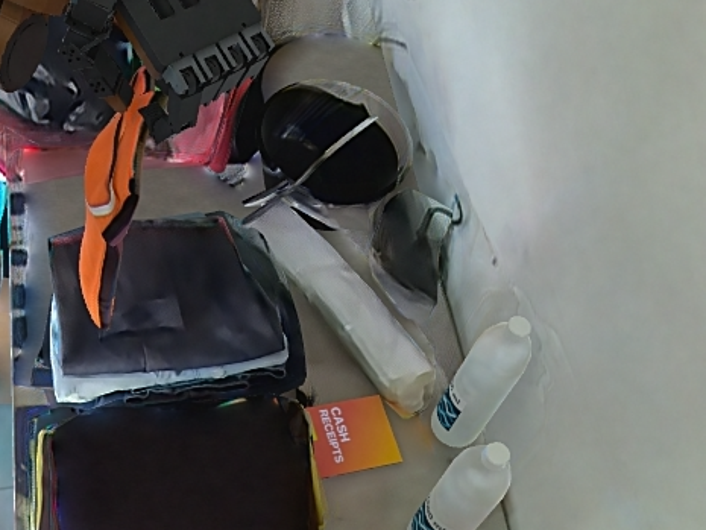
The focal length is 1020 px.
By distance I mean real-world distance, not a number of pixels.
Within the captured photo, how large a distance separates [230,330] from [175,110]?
0.389m

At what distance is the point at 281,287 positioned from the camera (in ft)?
4.806

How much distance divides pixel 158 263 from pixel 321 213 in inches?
14.05

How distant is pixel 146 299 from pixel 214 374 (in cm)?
14.1

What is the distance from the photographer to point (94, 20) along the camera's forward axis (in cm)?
98.1

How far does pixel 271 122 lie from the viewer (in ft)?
5.578

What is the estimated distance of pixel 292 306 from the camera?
4.777ft

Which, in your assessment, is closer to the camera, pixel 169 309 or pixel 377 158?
pixel 169 309

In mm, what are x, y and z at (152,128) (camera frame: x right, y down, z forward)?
(-212, -142, 1087)

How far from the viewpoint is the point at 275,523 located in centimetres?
127.7

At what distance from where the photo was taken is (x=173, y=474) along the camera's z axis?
1.296 m

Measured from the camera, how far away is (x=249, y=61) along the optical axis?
41.38 inches

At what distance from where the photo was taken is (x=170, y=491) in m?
1.284

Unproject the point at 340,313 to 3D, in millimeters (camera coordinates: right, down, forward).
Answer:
(-19, 75, 1544)

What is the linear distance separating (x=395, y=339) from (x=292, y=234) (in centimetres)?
22.1
